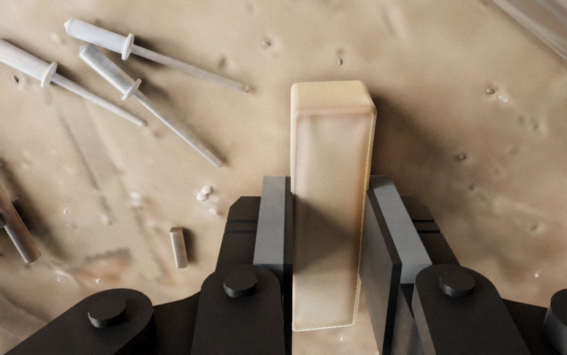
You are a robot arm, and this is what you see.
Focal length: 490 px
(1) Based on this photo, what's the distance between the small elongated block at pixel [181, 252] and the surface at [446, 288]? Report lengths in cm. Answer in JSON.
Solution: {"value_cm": 8.3}
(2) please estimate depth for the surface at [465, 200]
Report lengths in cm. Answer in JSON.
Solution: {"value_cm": 13.2}
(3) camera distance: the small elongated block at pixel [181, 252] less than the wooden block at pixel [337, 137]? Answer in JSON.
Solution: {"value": false}
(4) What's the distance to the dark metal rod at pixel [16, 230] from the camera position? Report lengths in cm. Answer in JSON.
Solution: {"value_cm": 12.9}
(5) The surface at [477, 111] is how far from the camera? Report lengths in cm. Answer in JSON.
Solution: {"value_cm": 12.1}
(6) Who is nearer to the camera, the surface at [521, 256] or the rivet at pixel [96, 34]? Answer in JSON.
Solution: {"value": "rivet at pixel [96, 34]"}
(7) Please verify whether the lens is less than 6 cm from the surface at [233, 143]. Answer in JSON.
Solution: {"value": false}
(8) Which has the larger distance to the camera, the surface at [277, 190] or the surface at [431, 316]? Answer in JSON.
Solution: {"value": "surface at [277, 190]"}
